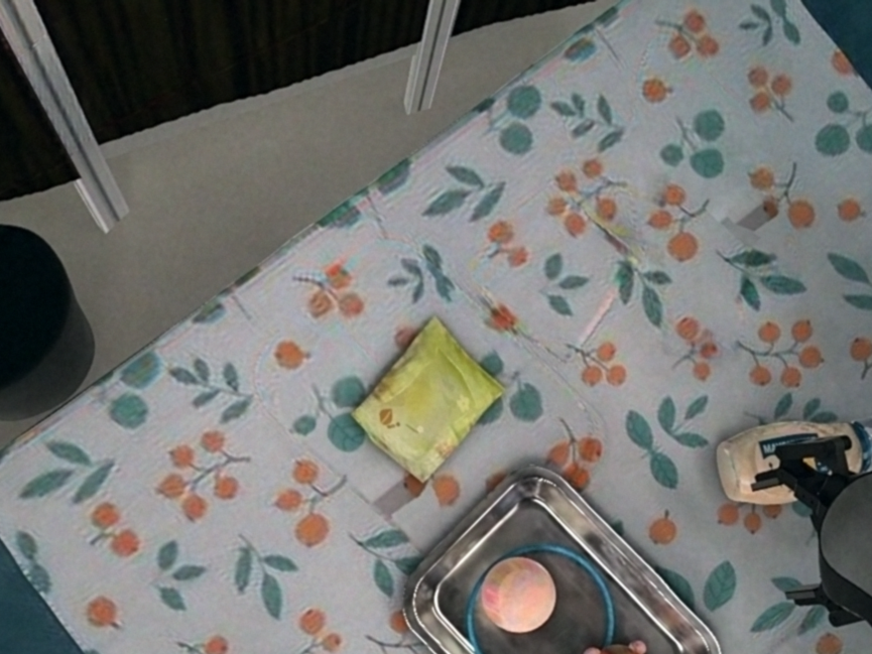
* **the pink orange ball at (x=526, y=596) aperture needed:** 6.2 centimetres
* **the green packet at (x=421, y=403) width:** 11.6 centimetres
